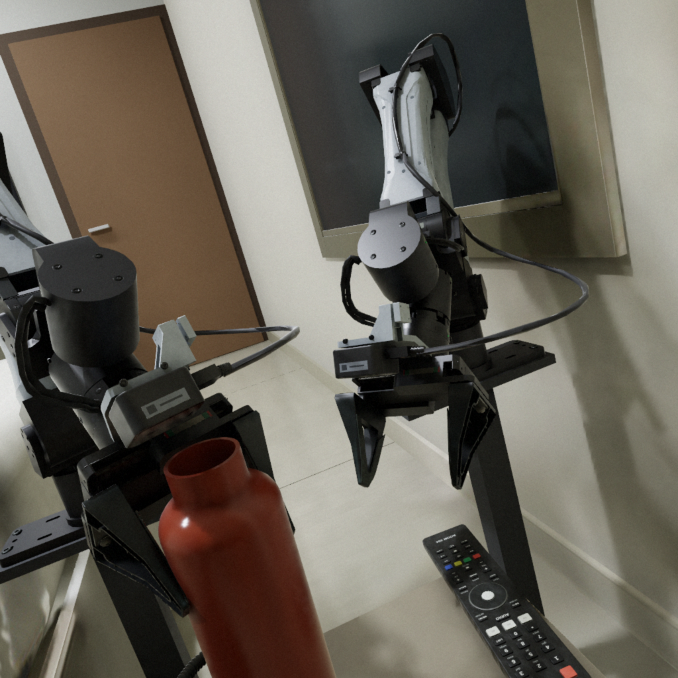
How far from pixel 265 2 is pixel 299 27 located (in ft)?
0.88

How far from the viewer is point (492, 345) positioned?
0.97 metres

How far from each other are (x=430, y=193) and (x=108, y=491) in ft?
1.33

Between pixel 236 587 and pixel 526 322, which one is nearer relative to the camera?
pixel 236 587

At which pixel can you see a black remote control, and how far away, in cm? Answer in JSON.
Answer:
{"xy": [461, 553], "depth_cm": 52.7}

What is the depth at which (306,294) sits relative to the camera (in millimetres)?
2233

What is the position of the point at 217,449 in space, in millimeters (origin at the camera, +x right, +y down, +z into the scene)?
(-74, 67, 329)

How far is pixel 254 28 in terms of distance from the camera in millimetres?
1699

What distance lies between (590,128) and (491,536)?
53.1 centimetres

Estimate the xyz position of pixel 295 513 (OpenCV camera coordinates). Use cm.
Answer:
(-11.6, 46.8, 145.5)

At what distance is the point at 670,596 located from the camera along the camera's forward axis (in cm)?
74.5

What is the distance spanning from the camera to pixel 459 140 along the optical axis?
847mm

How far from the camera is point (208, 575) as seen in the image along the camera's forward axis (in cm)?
28.8

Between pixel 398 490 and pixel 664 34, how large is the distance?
3.786 feet

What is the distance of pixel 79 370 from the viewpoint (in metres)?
0.38

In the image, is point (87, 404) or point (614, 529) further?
point (614, 529)

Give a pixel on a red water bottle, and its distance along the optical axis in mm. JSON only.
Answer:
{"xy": [223, 542], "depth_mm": 285}

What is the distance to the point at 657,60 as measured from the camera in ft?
1.69

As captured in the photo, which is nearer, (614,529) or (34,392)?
(34,392)
